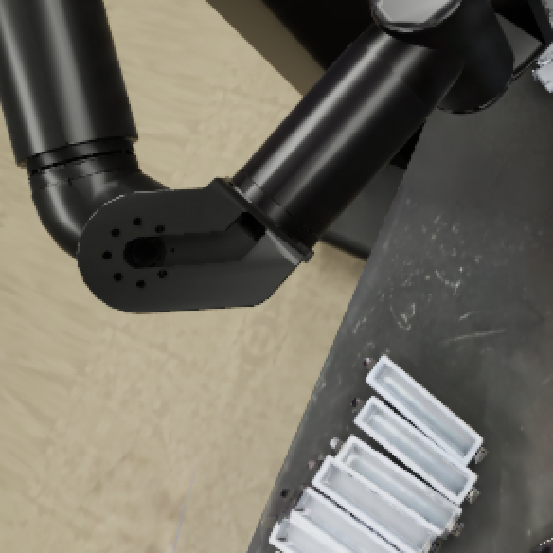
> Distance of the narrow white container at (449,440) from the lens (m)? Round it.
About 0.9 m.
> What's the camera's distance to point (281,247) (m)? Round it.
About 0.5 m.
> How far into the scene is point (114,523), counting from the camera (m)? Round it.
About 2.1 m.
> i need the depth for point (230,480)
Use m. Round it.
About 2.0 m.
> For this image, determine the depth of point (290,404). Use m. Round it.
About 2.0 m.
